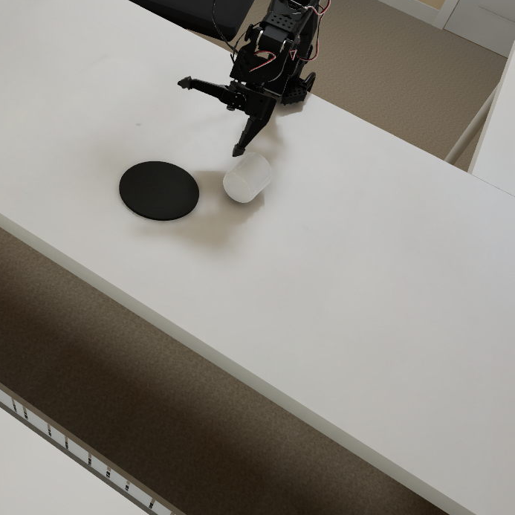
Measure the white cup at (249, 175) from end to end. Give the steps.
Actual size ≈ 7.8 cm
Edges: (229, 195), (266, 160)
Size in pixels = √((266 - 229)² + (195 - 160)²) = 51 px
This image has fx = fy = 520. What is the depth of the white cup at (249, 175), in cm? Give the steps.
Depth = focal length × actual size / size in pixels = 520 × 7.8 / 51 = 79.5 cm
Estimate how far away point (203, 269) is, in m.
0.71
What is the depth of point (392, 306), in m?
0.74
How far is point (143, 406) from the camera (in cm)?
132.0
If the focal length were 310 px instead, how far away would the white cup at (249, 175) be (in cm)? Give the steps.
Depth = focal length × actual size / size in pixels = 310 × 7.8 / 51 = 47.4 cm
